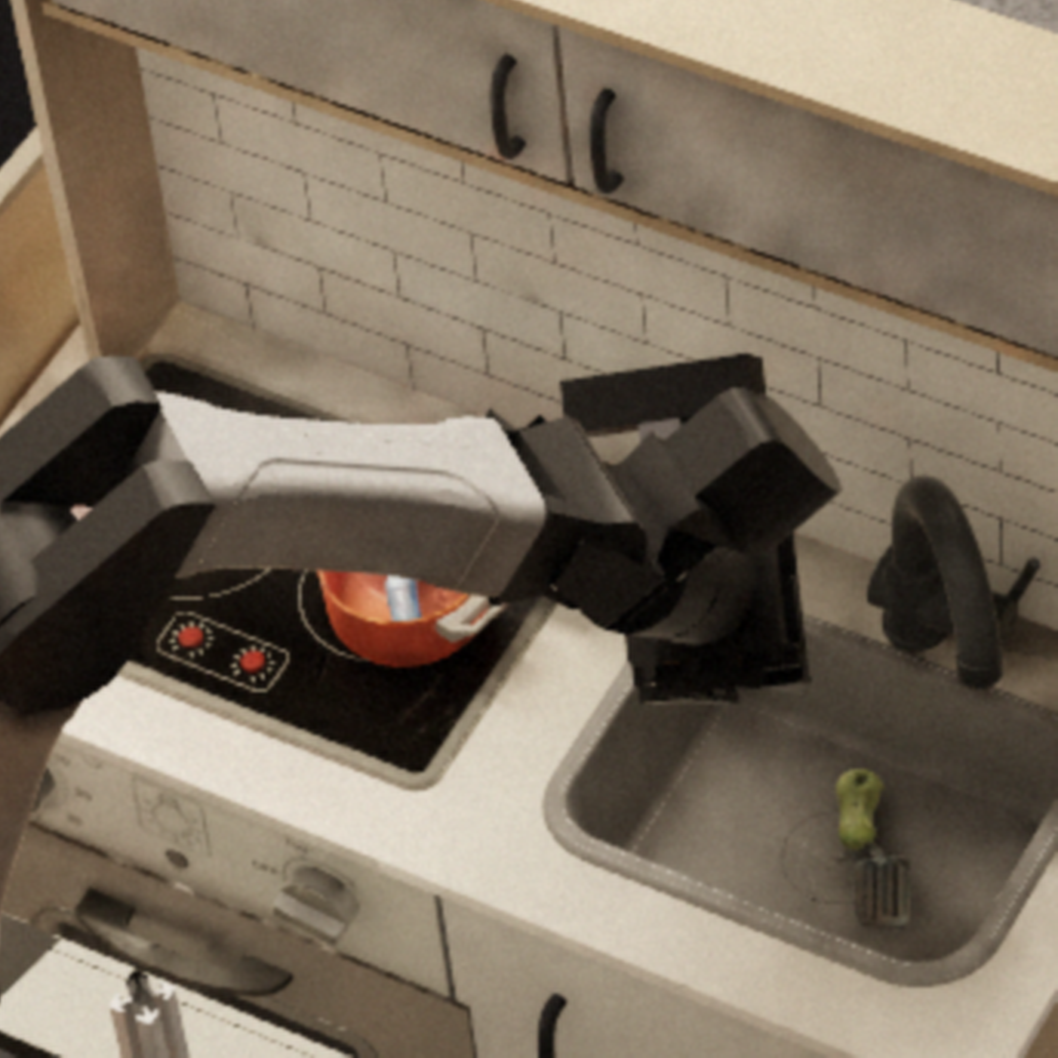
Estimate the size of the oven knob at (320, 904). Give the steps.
True span: about 3.8 cm
Edge pixels: (283, 884), (353, 922)
Apparent span = sqrt((353 - 283)^2 + (922 - 884)^2) = 80 px
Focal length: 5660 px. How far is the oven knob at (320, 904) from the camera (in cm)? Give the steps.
Distance from the camera = focal length * true span / apparent span = 5660 * 3.8 / 80 = 268.9 cm
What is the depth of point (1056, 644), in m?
2.741
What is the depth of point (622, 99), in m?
2.518
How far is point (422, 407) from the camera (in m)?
2.881
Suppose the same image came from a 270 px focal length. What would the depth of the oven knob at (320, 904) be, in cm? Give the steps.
Distance from the camera = focal length * true span / apparent span = 270 * 3.8 / 80 = 12.8 cm
